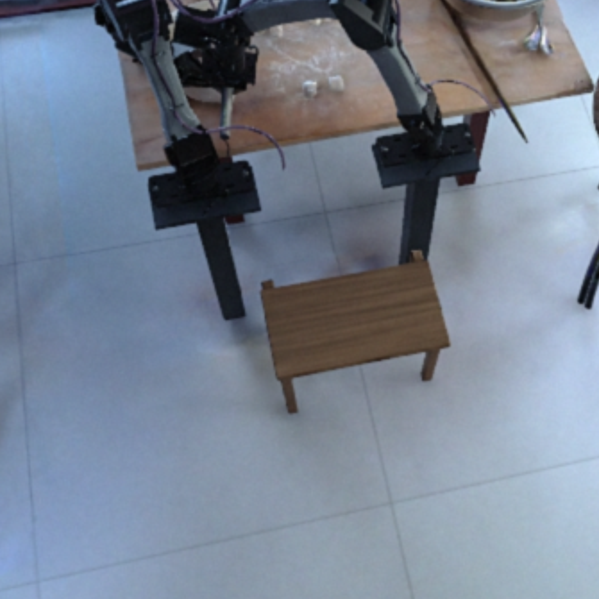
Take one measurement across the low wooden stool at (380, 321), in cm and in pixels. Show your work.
Physical size: about 38.6 cm
Endpoints: (270, 349), (441, 307)
Apparent size = sqrt((441 - 270)^2 + (349 - 307)^2) = 176 px
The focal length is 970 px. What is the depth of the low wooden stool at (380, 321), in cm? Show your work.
Depth = focal length * physical size / apparent size = 970 * 38.6 / 176 = 212.7 cm
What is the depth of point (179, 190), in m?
1.91
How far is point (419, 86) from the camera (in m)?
1.83
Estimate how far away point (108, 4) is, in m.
1.62
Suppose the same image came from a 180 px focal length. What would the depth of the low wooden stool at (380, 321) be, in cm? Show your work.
Depth = focal length * physical size / apparent size = 180 * 38.6 / 176 = 39.5 cm
